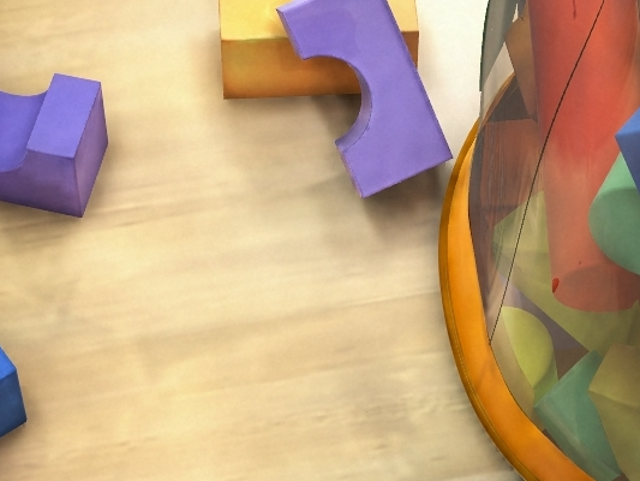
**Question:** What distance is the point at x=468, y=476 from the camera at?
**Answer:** 88.2 cm

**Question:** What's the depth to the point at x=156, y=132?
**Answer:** 96.6 cm

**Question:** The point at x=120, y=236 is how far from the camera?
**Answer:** 93.9 cm

